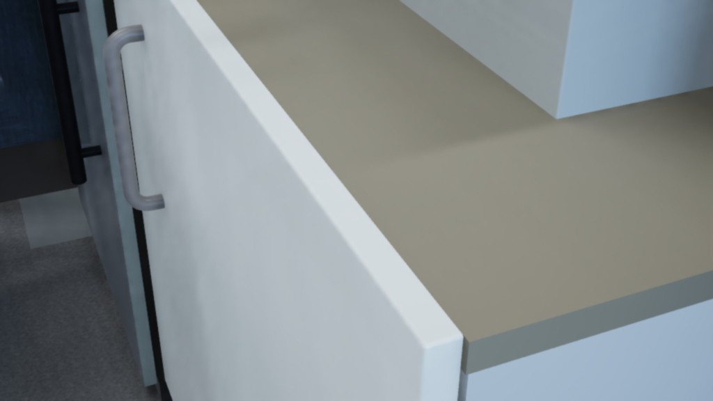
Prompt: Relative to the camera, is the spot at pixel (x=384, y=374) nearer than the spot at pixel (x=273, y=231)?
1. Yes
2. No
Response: 1. Yes

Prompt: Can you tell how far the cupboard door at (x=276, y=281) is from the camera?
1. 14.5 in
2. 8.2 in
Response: 1. 14.5 in

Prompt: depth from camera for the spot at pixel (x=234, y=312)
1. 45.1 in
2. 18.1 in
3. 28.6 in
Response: 2. 18.1 in

